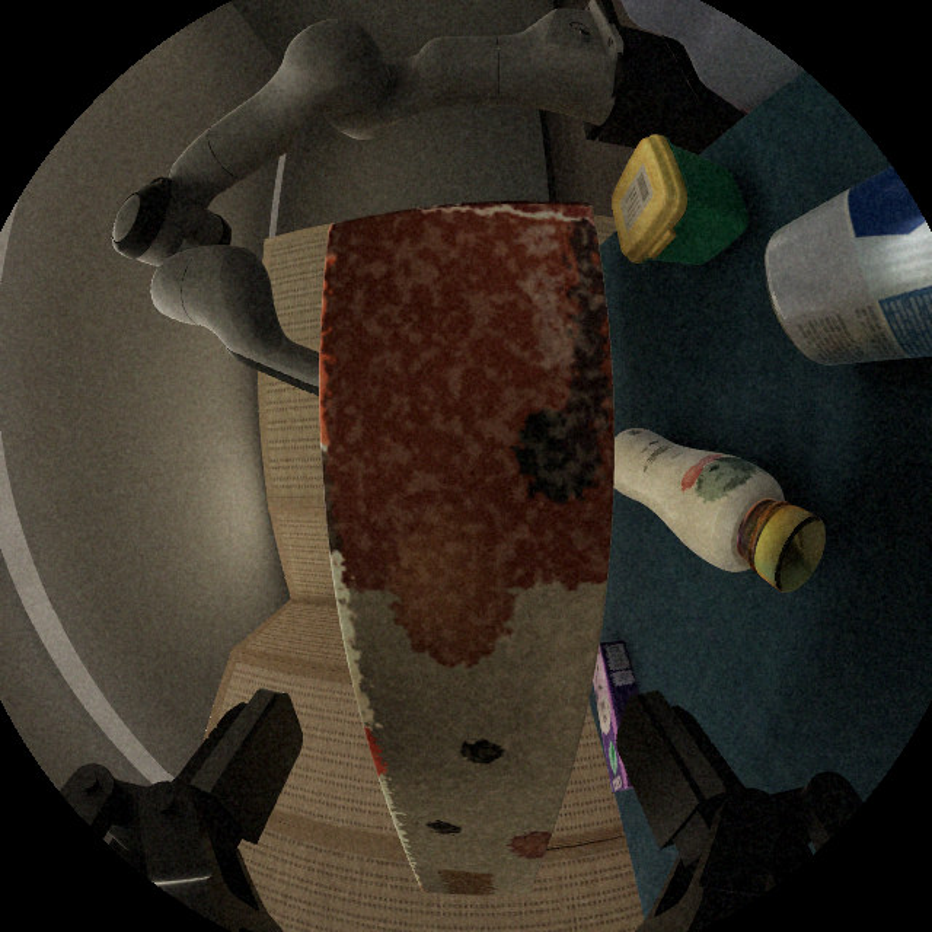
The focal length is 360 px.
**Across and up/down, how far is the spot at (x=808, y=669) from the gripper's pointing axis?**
right: 7.5 inches; down: 2.0 inches

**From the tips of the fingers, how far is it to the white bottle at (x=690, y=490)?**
6.7 inches

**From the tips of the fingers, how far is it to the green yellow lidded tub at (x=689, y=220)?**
10.5 inches

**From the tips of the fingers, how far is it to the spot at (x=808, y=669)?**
7.8 inches

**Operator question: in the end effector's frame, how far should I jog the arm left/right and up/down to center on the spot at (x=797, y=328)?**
right: 5.1 inches; up: 4.6 inches

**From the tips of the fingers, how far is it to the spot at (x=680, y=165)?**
11.1 inches

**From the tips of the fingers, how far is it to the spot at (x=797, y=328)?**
6.9 inches

